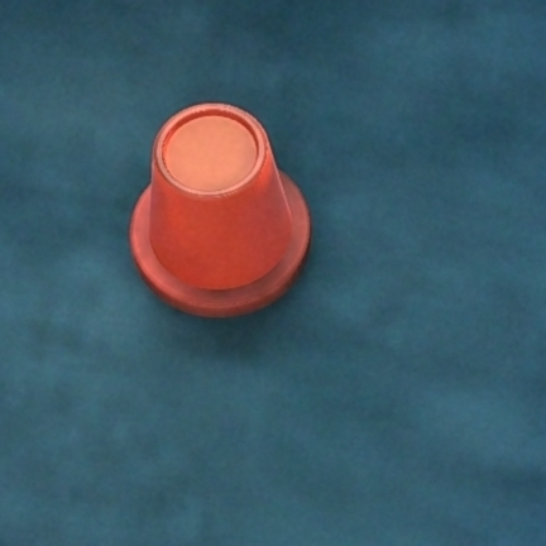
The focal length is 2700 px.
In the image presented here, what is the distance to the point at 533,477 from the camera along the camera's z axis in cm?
46.8

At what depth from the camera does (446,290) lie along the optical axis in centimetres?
48.9

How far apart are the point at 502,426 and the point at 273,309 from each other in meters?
0.047

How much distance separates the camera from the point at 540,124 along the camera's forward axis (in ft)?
1.660

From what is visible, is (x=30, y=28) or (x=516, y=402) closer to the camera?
(x=516, y=402)

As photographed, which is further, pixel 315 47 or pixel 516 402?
pixel 315 47

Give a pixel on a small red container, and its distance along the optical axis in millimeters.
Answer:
(219,175), 470 millimeters

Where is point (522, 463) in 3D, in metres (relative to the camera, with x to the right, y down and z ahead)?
(0.043, 0.033, 0.470)

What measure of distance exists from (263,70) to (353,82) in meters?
0.017

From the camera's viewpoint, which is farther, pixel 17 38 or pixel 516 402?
pixel 17 38

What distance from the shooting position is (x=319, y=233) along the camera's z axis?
496 millimetres

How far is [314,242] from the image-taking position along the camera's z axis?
1.624 feet

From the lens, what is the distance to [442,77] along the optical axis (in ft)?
1.681

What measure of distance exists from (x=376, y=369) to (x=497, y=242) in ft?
0.113

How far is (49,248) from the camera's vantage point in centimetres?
49.7

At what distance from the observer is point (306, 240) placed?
491 millimetres

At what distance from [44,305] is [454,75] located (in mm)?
90

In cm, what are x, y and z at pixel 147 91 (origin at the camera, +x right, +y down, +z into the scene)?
(-2.4, -3.5, 51.4)
